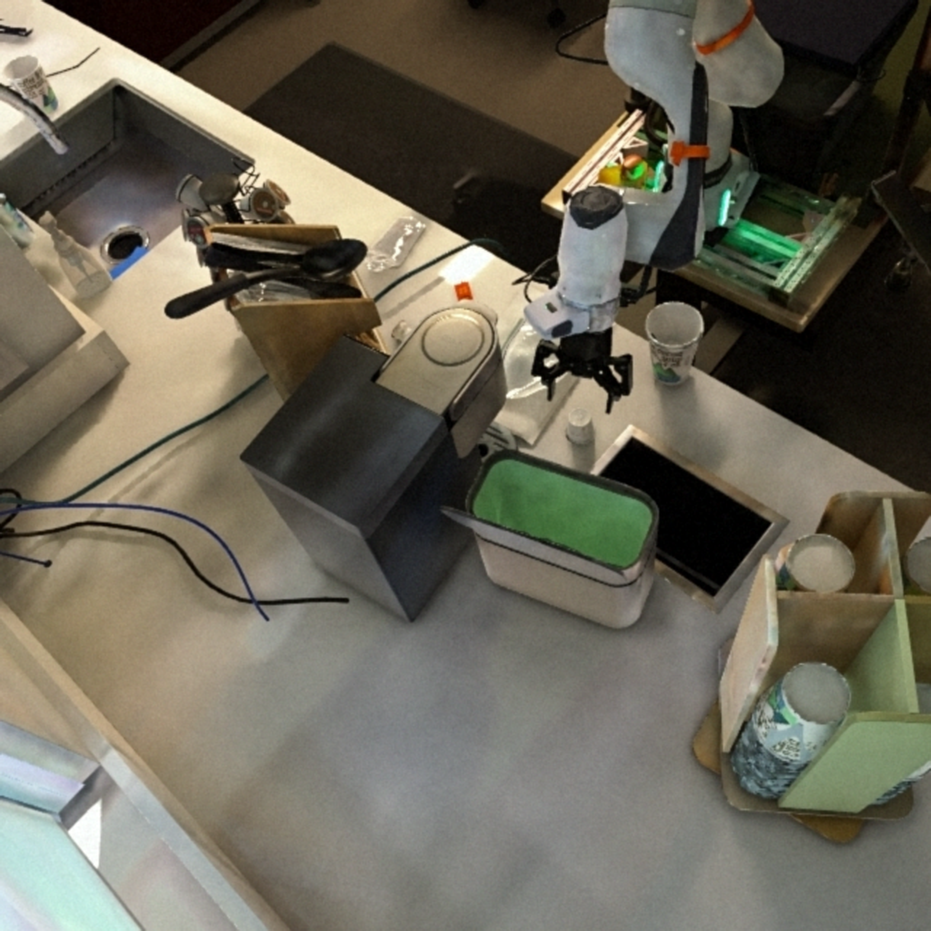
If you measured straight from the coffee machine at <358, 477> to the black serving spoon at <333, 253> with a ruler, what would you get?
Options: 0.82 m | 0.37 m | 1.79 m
0.37 m

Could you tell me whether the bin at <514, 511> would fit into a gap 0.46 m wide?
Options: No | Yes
Yes

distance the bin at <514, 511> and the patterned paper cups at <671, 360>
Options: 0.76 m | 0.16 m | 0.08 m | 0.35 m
0.35 m

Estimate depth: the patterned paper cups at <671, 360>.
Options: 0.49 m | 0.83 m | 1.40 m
1.40 m

